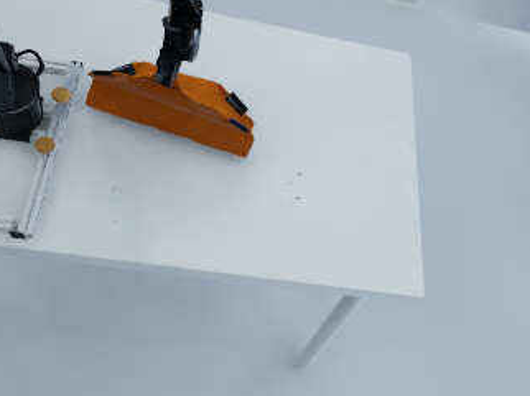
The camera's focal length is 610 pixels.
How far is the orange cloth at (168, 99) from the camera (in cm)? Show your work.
Actual span ≈ 29.7 cm
Opposite edges: (89, 73), (253, 127)
Span in pixels = sqrt((253 - 89)^2 + (127 - 73)^2) = 173 px
Distance = focal length * actual span / span in pixels = 610 * 29.7 / 173 = 104.7 cm
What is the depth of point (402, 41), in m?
2.426
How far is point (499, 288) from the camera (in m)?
1.938
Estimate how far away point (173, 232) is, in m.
0.991
